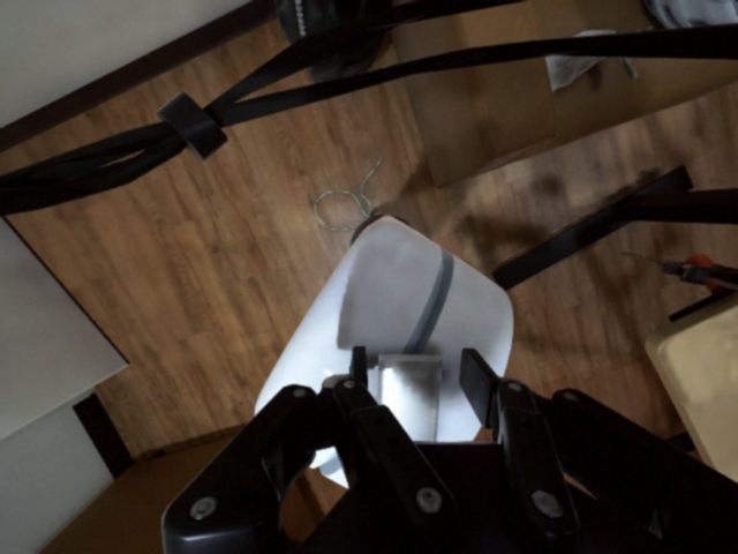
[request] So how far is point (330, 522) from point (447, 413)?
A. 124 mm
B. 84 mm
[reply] A
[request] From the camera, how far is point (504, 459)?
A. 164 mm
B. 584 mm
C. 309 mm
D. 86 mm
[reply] D
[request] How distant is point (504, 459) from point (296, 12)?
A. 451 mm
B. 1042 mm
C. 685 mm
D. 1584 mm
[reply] B
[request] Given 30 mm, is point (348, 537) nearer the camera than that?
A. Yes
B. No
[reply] B
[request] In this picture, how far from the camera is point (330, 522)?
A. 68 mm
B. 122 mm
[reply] A
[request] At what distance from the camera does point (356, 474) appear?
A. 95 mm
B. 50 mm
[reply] A
